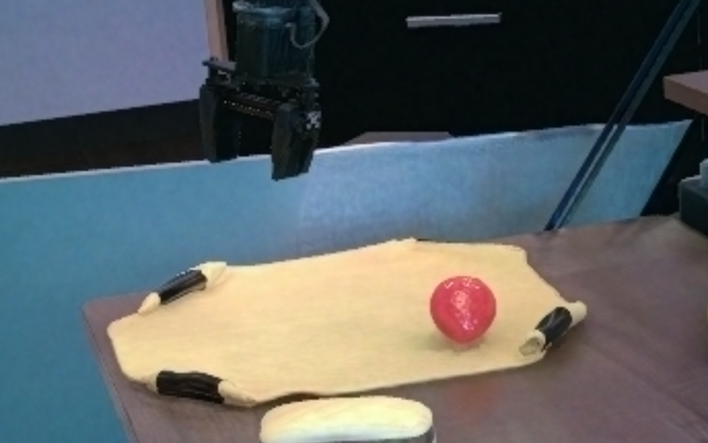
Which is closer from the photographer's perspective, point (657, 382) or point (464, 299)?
point (657, 382)

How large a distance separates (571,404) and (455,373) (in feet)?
0.282

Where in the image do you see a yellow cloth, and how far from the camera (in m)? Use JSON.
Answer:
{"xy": [334, 301], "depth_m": 1.319}

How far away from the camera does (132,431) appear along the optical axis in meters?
1.117

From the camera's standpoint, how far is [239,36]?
122.4 centimetres

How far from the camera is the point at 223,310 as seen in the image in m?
1.324

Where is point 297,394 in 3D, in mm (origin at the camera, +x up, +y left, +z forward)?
(-103, 34, 1151)

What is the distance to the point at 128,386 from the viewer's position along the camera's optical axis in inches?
46.96

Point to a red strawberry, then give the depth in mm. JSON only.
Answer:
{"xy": [459, 308], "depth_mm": 1190}

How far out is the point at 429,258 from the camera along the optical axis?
1.395 meters

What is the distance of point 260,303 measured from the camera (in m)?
1.330

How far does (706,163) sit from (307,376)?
41.4 centimetres

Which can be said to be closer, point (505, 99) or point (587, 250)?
point (587, 250)

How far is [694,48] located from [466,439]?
1.463 meters

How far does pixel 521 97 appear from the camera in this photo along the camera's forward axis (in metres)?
2.518

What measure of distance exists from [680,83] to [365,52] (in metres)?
1.171

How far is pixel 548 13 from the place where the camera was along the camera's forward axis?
2.478m

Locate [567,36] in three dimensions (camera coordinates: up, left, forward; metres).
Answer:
(0.237, -0.272, 2.478)

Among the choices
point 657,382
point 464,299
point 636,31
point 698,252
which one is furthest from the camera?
point 636,31
